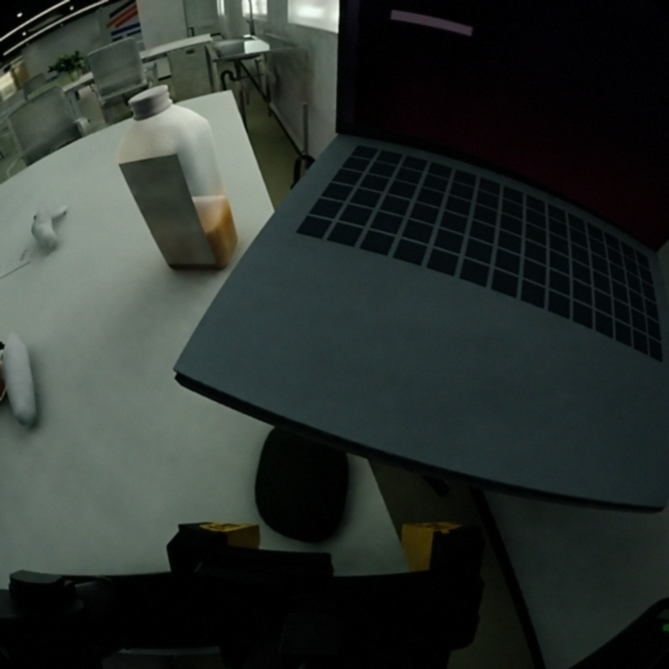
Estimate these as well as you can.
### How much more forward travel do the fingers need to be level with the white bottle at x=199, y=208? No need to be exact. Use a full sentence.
The gripper's remaining advance to be level with the white bottle at x=199, y=208 is 6 centimeters.

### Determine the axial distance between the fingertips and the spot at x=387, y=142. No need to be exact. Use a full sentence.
Along the tool axis, the spot at x=387, y=142 sits beyond the tool tip by 1 centimeter.

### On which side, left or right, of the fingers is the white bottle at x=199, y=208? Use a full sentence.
The side of the gripper that the white bottle at x=199, y=208 is on is the left.

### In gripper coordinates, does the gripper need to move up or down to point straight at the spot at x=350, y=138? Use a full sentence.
For pointing at the spot at x=350, y=138, the required vertical shift in the gripper frame is up.

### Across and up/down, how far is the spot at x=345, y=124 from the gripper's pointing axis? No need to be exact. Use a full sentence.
Aligning the claw with the spot at x=345, y=124 in the gripper's own frame takes 1 centimeter right and 32 centimeters up.

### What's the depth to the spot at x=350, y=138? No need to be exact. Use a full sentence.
From where the picture was taken, the spot at x=350, y=138 is about 23 centimeters away.

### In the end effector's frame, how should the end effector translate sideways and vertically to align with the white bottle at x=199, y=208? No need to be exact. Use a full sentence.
Aligning the claw with the white bottle at x=199, y=208 in the tool frame takes 13 centimeters left and 27 centimeters up.

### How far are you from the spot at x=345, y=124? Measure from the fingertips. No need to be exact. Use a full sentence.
The gap between the jaw tips and the spot at x=345, y=124 is about 32 centimeters.

